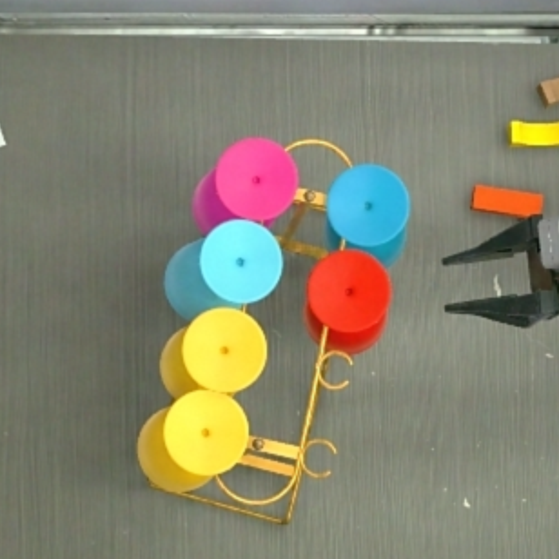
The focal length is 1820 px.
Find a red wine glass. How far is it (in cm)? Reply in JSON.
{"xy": [354, 294], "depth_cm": 164.4}
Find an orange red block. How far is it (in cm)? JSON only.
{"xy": [492, 200], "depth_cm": 200.1}
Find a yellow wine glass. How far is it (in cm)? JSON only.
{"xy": [218, 336], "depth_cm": 161.8}
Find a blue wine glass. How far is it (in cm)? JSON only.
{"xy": [238, 262], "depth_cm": 163.5}
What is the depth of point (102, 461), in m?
1.93
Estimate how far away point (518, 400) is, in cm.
198.1
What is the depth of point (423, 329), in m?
1.98
